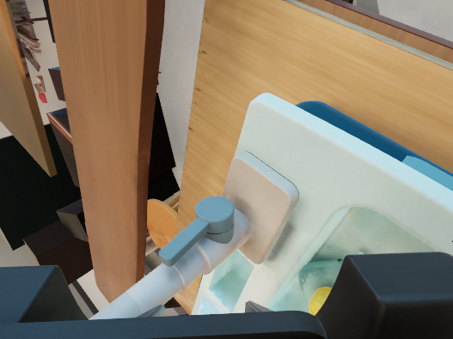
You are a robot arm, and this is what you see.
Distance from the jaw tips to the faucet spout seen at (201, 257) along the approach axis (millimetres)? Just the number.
43

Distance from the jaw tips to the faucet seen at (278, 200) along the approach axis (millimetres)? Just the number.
51

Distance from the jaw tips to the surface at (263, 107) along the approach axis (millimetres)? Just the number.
66

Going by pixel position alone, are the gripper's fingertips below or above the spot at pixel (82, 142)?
below

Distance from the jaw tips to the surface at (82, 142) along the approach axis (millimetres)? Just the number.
252

